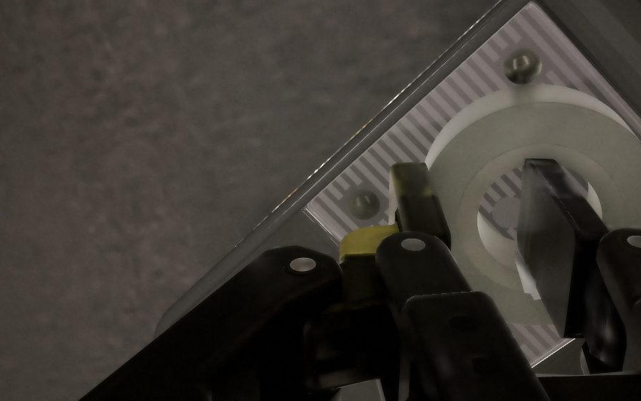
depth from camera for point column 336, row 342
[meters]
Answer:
0.122 meters
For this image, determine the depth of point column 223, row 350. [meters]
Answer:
0.101 meters
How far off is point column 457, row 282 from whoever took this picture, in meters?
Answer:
0.115 meters
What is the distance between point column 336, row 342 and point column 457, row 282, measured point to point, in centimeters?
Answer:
2.2 centimeters
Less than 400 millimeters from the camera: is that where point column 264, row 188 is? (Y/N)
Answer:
Y
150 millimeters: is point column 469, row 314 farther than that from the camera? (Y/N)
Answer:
N
